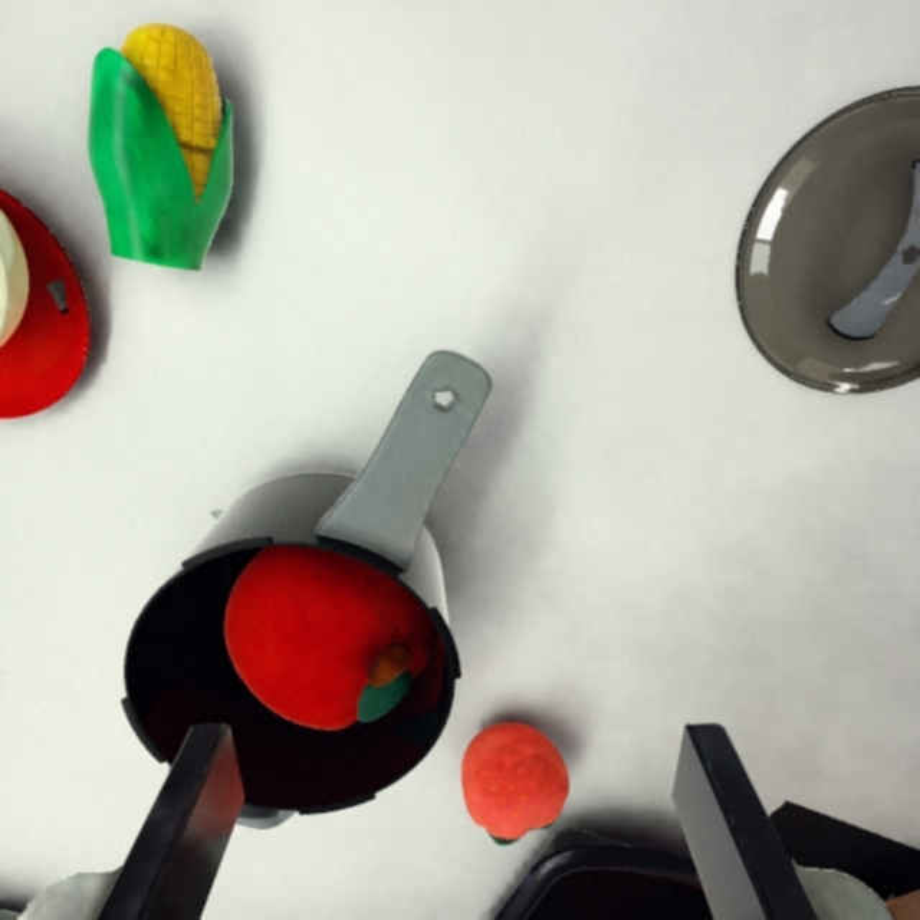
Could you check which is nearer to the camera, the red toy fruit at column 521, row 797 or the toy corn? -> the toy corn
The red toy fruit at column 521, row 797 width? -> 0.053 meters
